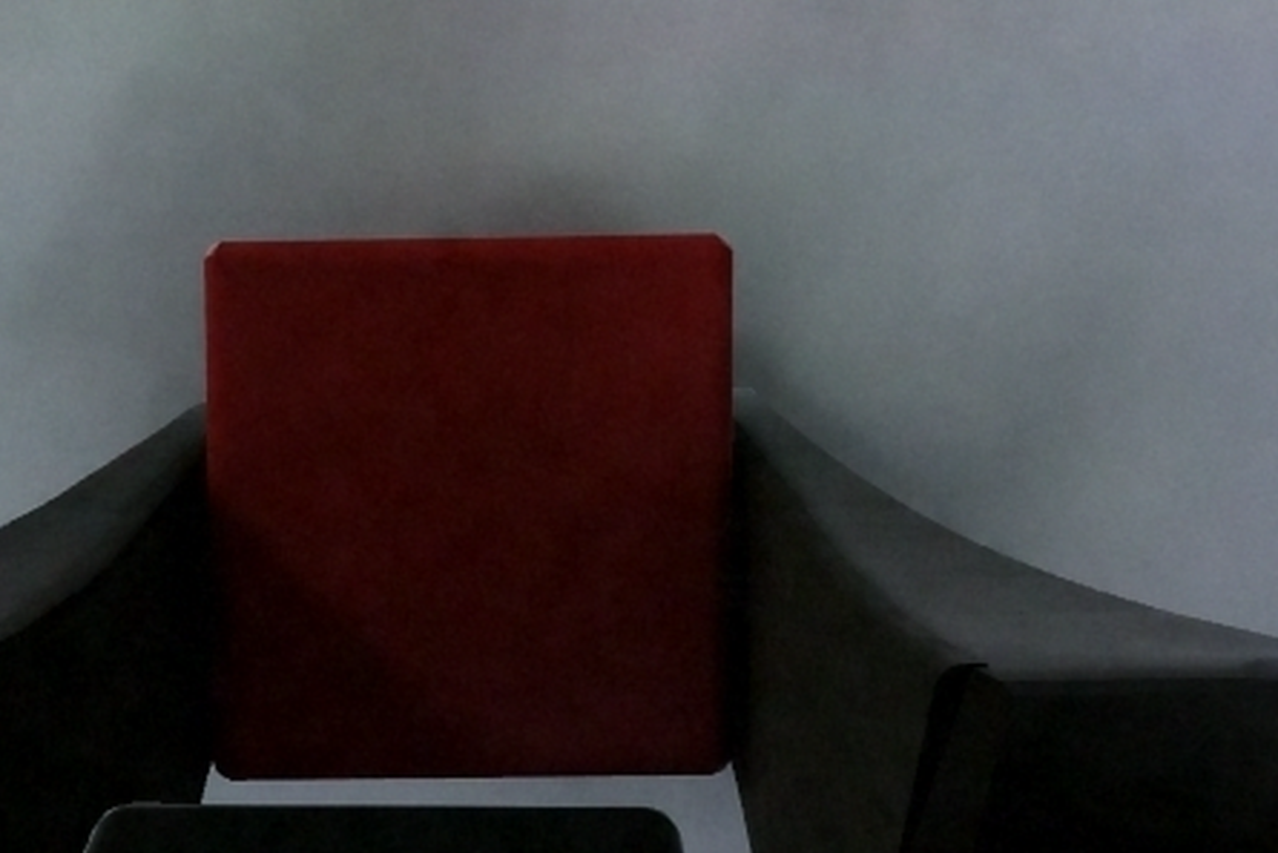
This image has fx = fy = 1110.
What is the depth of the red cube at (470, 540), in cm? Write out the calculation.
True size ~ 4.9 cm
Edges: (467, 238), (474, 777)
Size in pixels = sqrt((474 - 467)**2 + (777 - 238)**2) = 539 px
Distance from the camera = focal length * true size / size in pixels = 1110 * 4.9 / 539 = 10.1 cm
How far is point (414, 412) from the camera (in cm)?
10.0
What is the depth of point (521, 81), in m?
0.147
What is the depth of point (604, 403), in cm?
9.9
